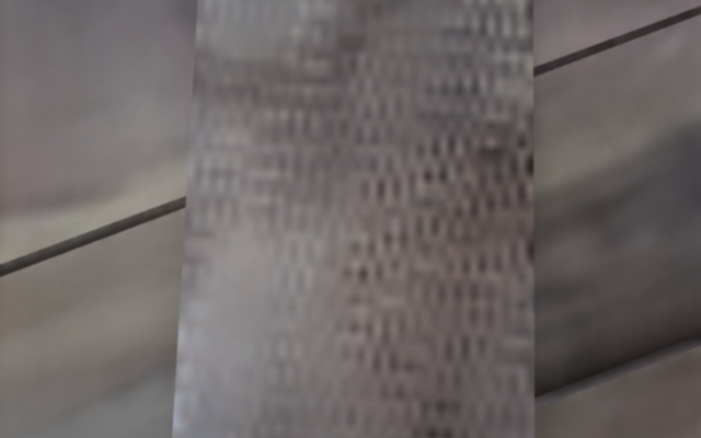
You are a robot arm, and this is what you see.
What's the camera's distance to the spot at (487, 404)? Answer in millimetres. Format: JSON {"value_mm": 91}
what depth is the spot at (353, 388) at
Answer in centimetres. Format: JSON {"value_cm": 9.3}
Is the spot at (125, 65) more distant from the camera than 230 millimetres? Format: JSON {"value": false}
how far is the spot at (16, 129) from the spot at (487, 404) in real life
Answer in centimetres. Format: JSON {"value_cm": 10.2}
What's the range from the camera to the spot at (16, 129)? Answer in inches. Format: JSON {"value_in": 5.9}
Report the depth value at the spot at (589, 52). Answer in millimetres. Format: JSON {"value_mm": 153}
